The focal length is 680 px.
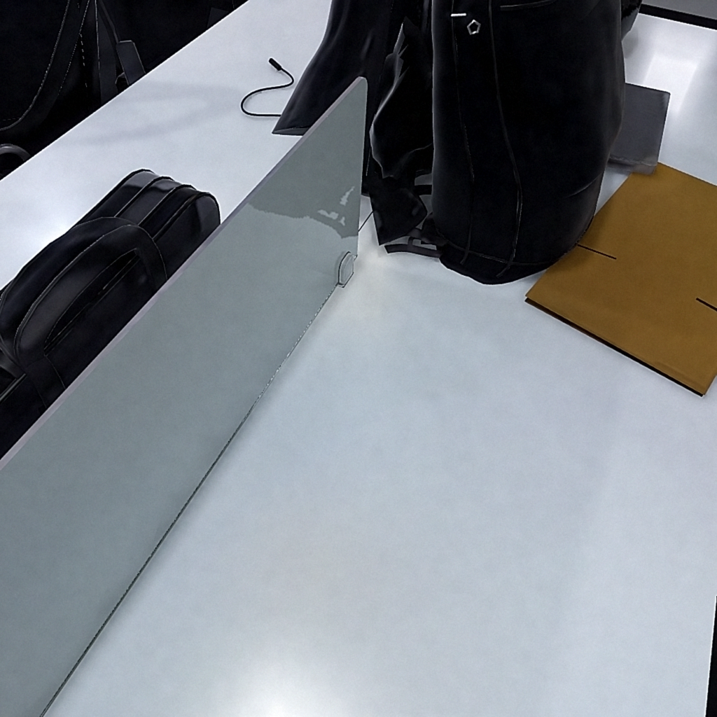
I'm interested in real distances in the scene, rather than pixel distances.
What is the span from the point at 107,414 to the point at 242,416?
29.7 centimetres

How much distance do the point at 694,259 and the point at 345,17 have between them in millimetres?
686

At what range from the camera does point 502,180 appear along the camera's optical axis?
911 millimetres

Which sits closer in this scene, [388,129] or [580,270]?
[388,129]

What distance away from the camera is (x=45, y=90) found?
1.303 m

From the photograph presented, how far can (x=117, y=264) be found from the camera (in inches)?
23.93

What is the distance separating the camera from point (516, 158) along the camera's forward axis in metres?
0.880

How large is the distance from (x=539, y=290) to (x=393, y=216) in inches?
9.87

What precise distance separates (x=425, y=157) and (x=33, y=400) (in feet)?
2.540

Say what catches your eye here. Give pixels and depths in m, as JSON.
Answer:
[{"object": "frosted glass divider", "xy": [241, 324], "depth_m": 0.750}, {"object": "black backpack", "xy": [514, 96], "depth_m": 0.834}]

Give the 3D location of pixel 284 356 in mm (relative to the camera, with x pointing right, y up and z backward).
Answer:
(-100, 2, -920)

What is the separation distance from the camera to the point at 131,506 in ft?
2.153

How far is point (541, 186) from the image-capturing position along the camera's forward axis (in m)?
0.907

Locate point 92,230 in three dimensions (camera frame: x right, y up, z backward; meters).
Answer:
(-0.232, 0.112, -0.591)

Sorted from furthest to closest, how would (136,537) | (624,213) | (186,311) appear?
(624,213)
(136,537)
(186,311)

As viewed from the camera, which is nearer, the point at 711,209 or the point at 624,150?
the point at 711,209

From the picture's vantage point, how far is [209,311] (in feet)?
2.190

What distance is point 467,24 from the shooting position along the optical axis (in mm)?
816
